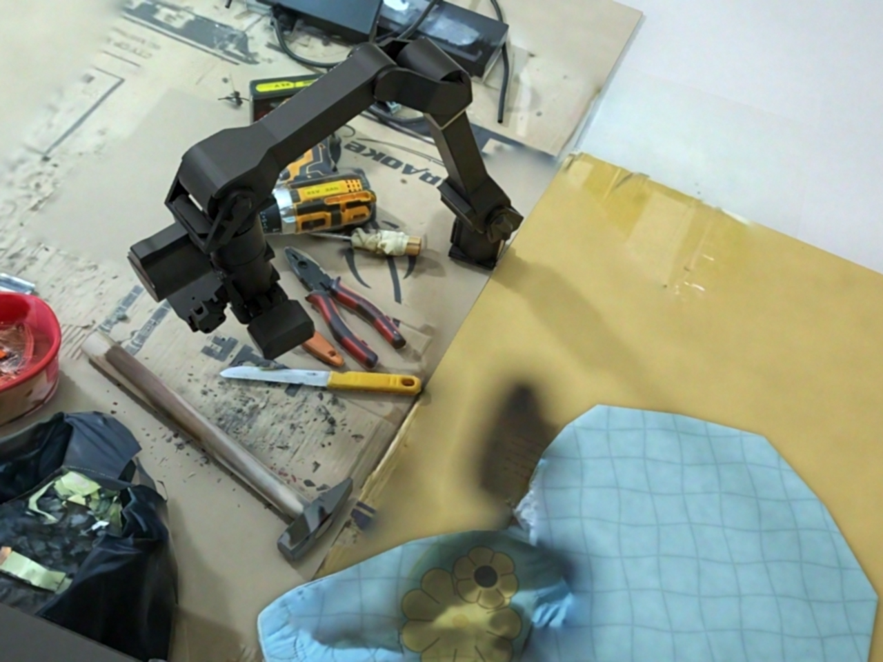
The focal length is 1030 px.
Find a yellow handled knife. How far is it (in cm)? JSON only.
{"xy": [328, 379], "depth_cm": 124.0}
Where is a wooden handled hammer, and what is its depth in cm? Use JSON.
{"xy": [308, 533], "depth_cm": 109.2}
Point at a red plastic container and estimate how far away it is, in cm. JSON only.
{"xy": [42, 383], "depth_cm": 113.8}
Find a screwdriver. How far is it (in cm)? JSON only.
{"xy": [365, 238], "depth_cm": 136.2}
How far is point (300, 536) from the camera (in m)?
1.090
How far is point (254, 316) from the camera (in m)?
1.087
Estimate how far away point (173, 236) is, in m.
0.975
